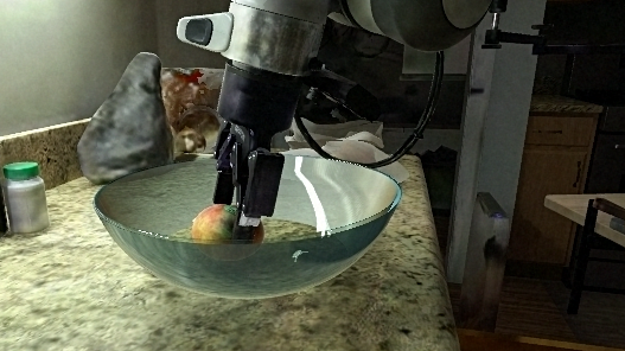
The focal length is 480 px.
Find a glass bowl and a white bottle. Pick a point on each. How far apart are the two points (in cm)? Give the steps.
Glass bowl: at (343, 197), depth ≈ 54.9 cm
White bottle: at (30, 193), depth ≈ 61.0 cm
Difference in the image plane ≈ 39.1 cm
Depth difference = 61.0 - 54.9 = 6.1 cm
Distance = √(difference in the image plane² + depth difference²) = √(39.1² + 6.1²) = 39.6 cm
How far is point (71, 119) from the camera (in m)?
0.907
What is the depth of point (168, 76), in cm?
110.6
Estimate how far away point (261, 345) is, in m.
0.384
